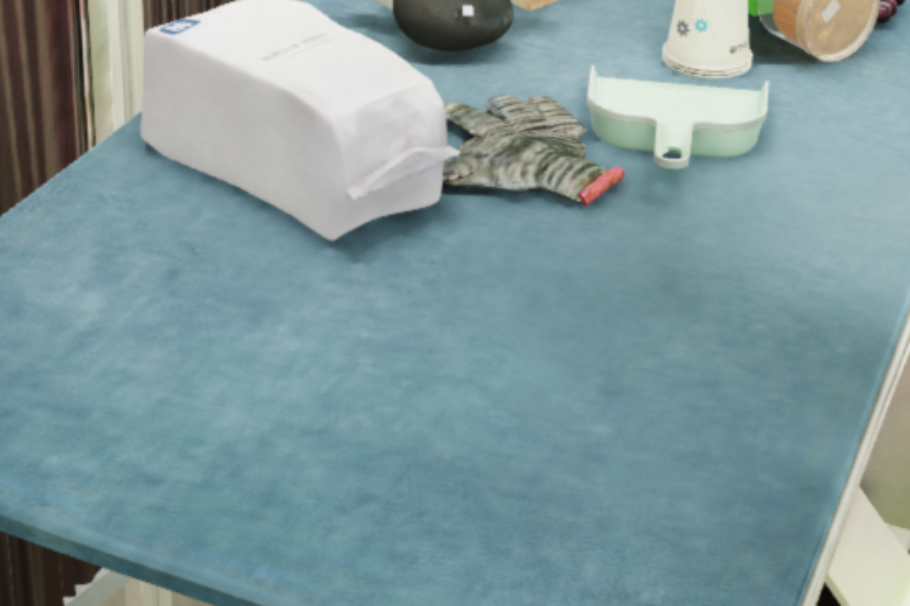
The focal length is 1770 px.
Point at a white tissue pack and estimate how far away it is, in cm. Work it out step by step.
Location: (298, 103)
Opposite edges: (145, 33), (442, 184)
Apparent size = sqrt((442 - 145)^2 + (184 - 33)^2) = 333 px
True size: about 23.8 cm
Distance = focal length * true size / apparent size = 1770 * 23.8 / 333 = 126.5 cm
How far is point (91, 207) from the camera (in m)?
1.219
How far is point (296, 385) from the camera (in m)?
1.043
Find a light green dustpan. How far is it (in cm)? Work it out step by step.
Location: (712, 134)
Opposite edges: (591, 113), (761, 128)
Apparent size = sqrt((761 - 591)^2 + (128 - 113)^2) = 171 px
True size: about 12.6 cm
Distance = focal length * true size / apparent size = 1770 * 12.6 / 171 = 130.4 cm
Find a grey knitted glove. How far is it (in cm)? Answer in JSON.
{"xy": [522, 160], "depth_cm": 126.2}
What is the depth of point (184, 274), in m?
1.146
